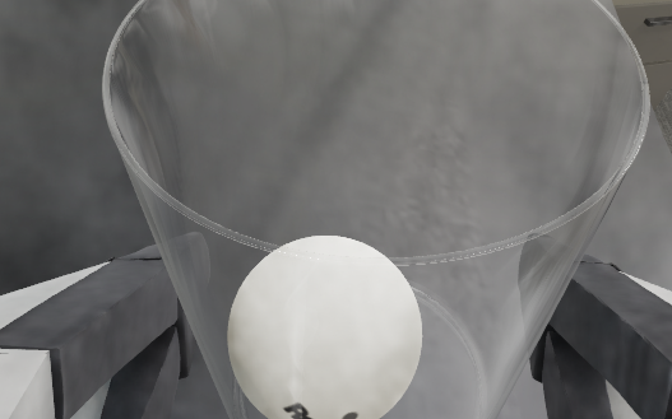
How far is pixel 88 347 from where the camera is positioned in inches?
4.10

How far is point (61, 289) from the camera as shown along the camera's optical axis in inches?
4.79

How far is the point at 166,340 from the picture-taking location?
143 millimetres

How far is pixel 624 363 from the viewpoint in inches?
4.27

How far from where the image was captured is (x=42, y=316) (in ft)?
0.35

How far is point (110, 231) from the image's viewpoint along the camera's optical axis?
0.26m

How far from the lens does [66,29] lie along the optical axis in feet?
1.02

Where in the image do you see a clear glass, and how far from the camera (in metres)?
[491,122], 0.148 metres

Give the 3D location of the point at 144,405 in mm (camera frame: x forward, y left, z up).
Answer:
(133, 31, -32)

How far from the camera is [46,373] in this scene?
0.09 metres

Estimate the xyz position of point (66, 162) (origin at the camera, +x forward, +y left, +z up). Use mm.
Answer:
(269, 92, 17)
